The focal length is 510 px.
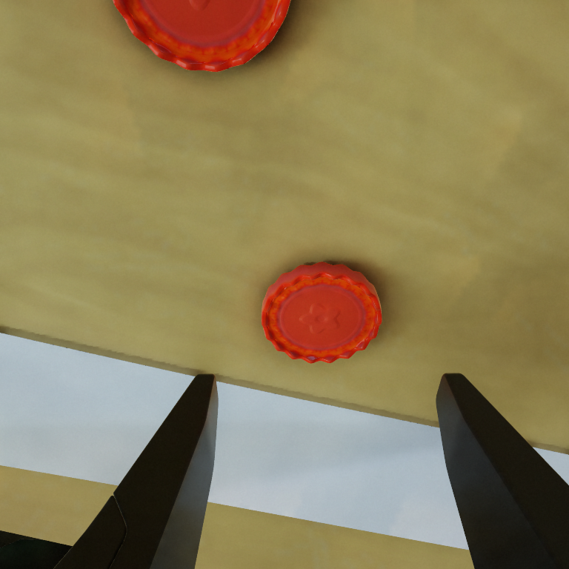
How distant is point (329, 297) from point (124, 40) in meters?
0.07

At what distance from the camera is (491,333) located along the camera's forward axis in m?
0.15

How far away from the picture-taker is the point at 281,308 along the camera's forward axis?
13.4 cm

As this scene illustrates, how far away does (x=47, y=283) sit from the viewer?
5.32 inches

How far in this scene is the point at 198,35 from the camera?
9.3cm

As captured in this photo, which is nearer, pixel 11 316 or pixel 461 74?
pixel 461 74

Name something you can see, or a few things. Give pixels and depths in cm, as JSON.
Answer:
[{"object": "red disc", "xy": [310, 331], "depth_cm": 13.9}]

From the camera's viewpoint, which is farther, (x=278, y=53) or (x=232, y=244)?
(x=232, y=244)

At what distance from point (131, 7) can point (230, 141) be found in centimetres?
3.1

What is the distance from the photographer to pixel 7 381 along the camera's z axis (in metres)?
0.16

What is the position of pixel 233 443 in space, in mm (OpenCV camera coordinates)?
(-18, 56, 178)

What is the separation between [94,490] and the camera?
20.0 centimetres

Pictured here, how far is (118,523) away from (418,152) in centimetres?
9.2

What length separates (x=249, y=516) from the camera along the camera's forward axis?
0.697ft

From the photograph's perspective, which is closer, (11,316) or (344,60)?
(344,60)

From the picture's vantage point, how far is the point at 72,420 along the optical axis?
17.1 centimetres

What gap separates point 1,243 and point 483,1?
0.12m

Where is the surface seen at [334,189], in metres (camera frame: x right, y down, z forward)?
(0.012, -0.022, 0.117)
